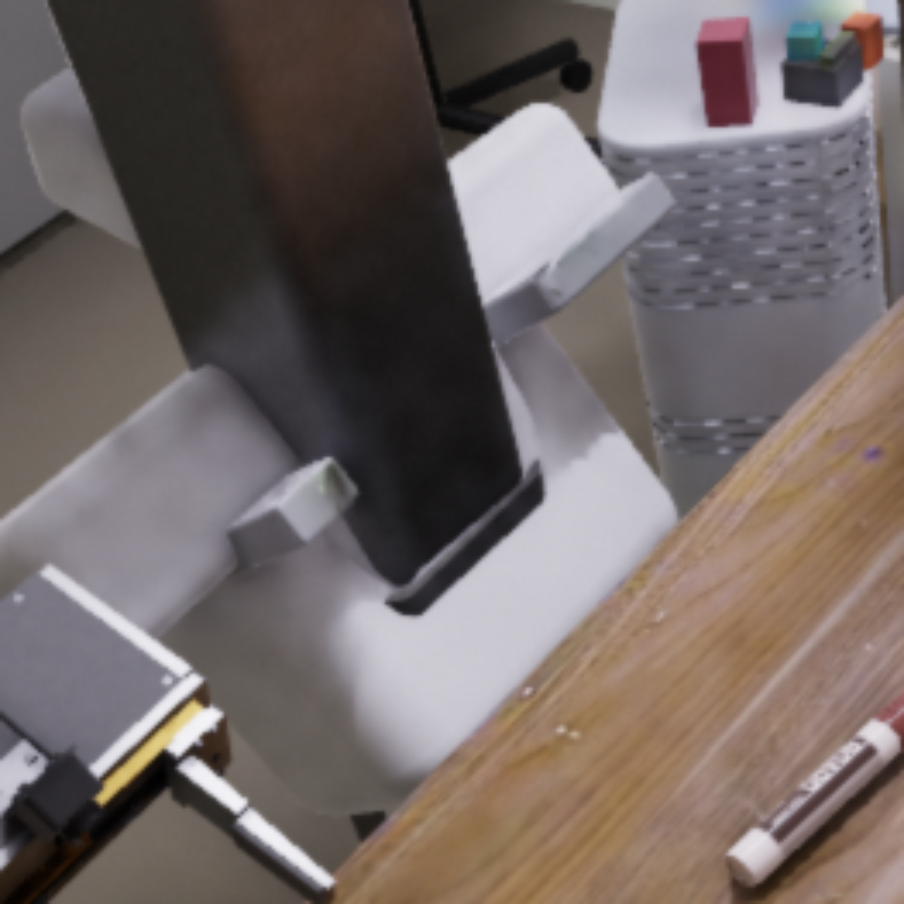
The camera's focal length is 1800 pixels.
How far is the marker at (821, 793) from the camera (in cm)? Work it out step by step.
Real span ~ 9.8 cm
Edges: (734, 875), (892, 728)
Span in pixels = sqrt((892 - 734)**2 + (875 - 728)**2) = 216 px
Distance from the camera = focal length * real span / span in pixels = 1800 * 9.8 / 216 = 81.7 cm
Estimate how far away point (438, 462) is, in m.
1.130
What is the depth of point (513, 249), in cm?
121.7
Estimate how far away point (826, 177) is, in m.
1.765
